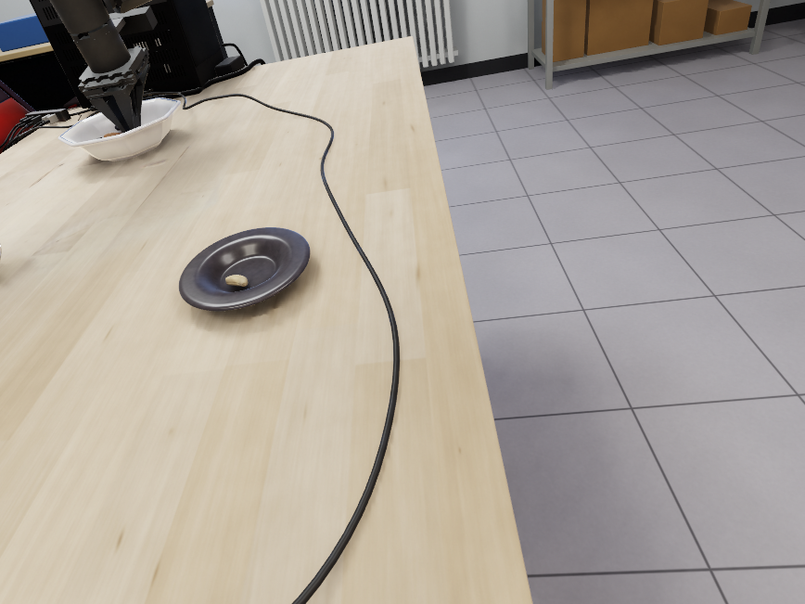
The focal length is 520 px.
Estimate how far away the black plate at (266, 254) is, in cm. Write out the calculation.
Physical size ~ 10.7 cm
Edges: (179, 291), (309, 247)
Size in the image = sqrt((309 - 179)**2 + (291 - 247)**2) = 137 px
Distance from the camera = focal length * physical size / size in the image = 520 * 10.7 / 137 = 40.6 cm
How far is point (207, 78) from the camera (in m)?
1.032
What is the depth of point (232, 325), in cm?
38.5
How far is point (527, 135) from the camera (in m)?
2.324
